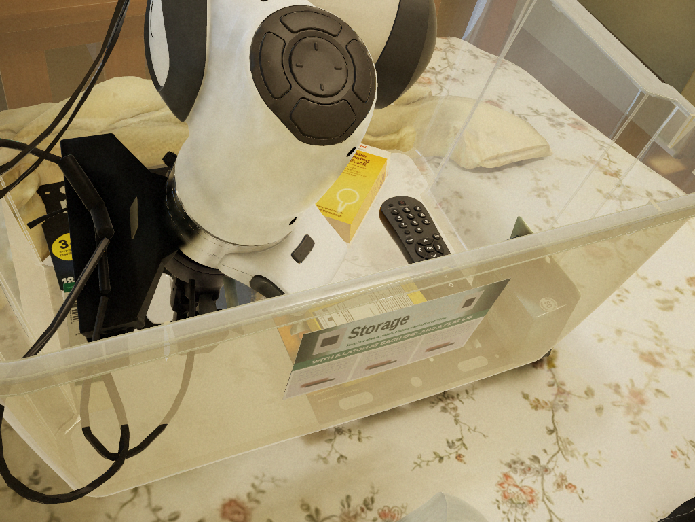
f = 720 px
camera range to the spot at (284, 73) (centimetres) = 34.3
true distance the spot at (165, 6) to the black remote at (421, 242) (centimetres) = 38.5
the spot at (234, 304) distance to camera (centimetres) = 49.2
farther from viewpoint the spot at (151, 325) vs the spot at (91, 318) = spot at (151, 325)
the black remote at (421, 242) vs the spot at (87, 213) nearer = spot at (87, 213)
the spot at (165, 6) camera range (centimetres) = 39.2
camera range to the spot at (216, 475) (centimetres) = 58.0
